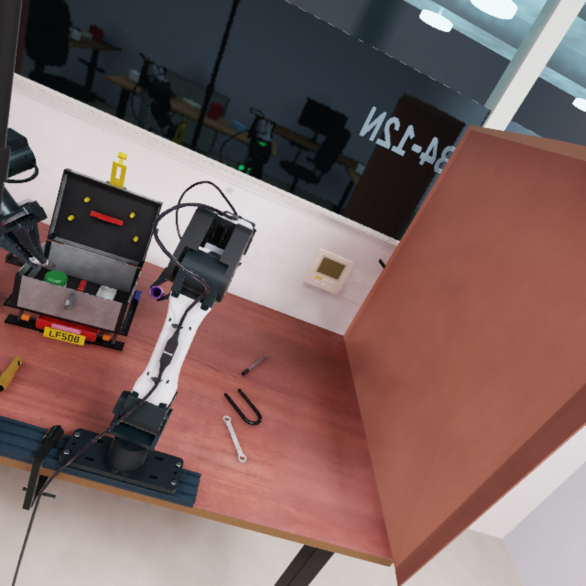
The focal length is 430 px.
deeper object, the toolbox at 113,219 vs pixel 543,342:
The toolbox at 113,219
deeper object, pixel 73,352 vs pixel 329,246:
Pixel 329,246
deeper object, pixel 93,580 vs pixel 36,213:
Pixel 93,580
